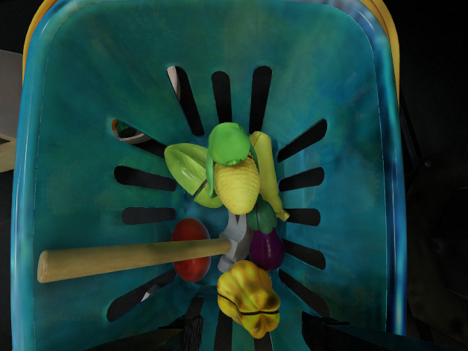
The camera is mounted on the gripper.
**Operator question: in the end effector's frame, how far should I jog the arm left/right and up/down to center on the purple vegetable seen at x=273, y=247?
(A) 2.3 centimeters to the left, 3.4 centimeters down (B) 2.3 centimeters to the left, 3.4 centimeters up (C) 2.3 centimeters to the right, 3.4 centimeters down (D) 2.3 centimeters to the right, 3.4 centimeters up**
(D)

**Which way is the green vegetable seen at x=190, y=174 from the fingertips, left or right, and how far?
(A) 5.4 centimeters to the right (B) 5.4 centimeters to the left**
(B)

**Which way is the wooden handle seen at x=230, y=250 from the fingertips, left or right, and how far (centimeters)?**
1.6 centimeters to the left.

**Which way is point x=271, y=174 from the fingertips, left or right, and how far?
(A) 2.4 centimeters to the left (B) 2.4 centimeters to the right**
(B)

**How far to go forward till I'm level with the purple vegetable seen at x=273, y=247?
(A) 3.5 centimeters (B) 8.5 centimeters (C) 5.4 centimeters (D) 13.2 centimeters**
(C)

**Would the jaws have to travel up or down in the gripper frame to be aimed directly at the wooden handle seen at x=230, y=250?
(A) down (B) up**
(B)

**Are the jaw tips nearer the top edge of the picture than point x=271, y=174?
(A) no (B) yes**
(A)

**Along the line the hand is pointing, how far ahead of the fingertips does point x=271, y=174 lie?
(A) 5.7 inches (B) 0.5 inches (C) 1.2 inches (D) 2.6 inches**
(D)

